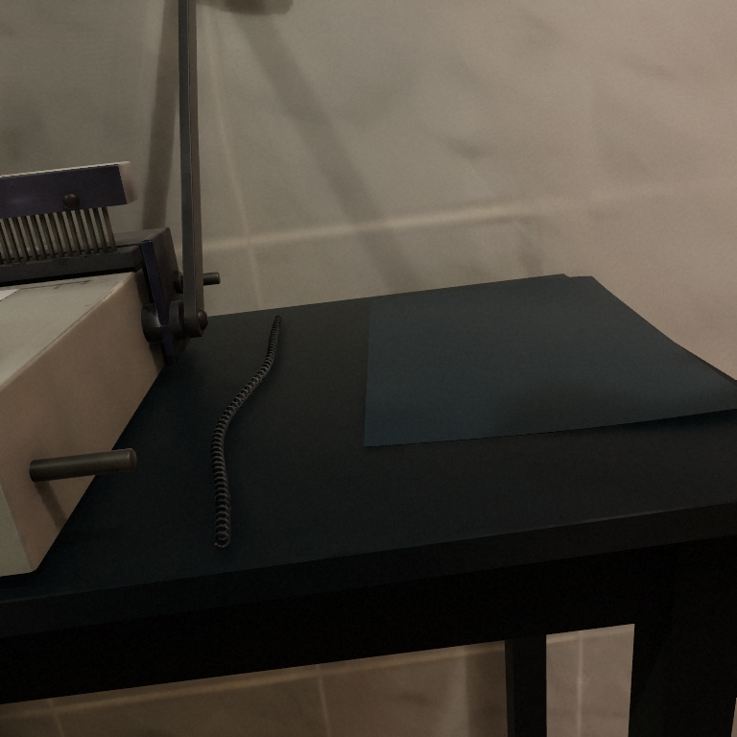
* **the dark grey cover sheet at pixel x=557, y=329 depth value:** 51cm
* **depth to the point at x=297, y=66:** 59cm
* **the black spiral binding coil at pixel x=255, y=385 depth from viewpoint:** 45cm
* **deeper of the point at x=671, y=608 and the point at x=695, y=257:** the point at x=695, y=257
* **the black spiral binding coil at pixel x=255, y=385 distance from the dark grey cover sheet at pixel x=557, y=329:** 23cm
